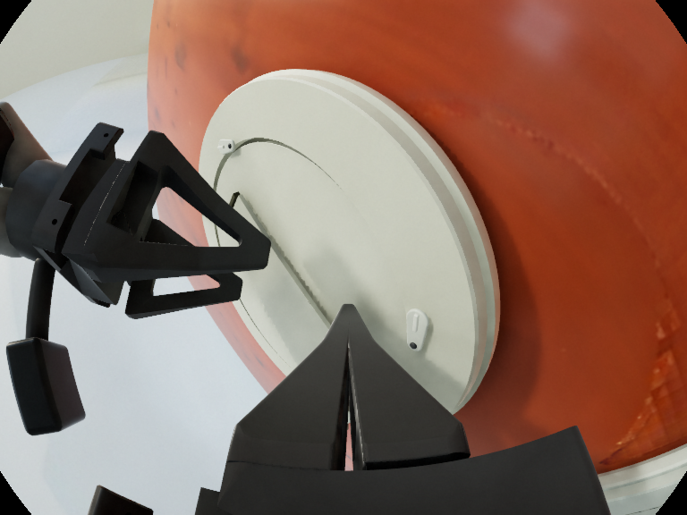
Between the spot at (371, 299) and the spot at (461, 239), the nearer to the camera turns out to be the spot at (461, 239).
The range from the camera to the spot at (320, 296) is 13.7 cm.
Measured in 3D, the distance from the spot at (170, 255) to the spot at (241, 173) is 7.0 cm.
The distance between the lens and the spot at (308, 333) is 15.2 cm.
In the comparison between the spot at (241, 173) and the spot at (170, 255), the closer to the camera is the spot at (170, 255).
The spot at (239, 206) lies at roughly 15.1 cm from the camera.
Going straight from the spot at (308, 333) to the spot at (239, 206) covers 8.3 cm.
